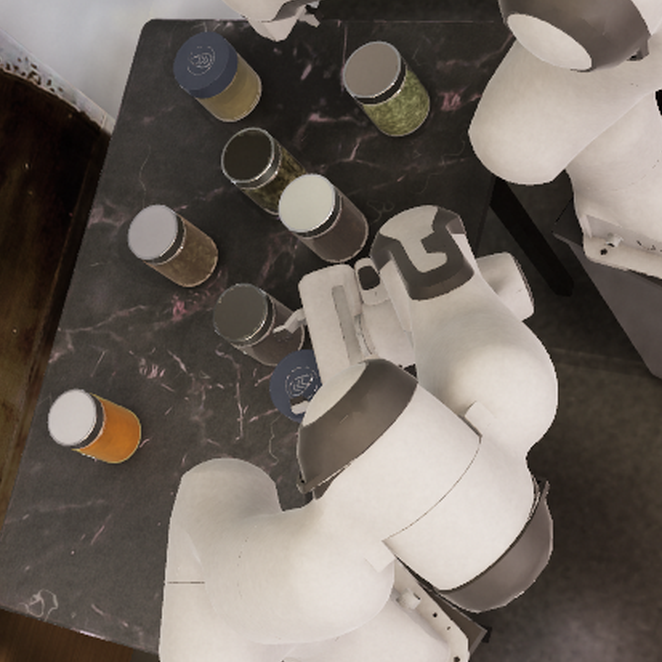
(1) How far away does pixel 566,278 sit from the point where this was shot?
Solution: It's 2230 millimetres away.
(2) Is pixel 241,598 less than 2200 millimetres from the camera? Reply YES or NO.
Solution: YES
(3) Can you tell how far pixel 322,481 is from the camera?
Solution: Looks like 912 millimetres.
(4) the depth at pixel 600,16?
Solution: Approximately 839 millimetres.
